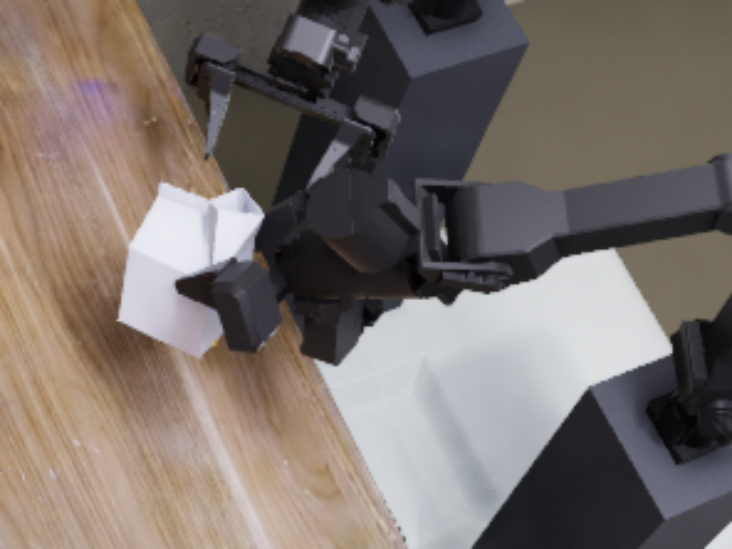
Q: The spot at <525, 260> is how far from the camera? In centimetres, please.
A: 136 centimeters
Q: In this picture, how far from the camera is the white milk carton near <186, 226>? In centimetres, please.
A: 148 centimeters
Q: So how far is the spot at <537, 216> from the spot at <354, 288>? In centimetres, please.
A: 15 centimeters
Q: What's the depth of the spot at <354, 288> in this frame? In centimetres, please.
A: 141 centimeters
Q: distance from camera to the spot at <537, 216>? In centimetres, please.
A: 136 centimeters
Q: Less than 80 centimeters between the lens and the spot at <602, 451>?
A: No
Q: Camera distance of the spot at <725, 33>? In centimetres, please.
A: 311 centimeters
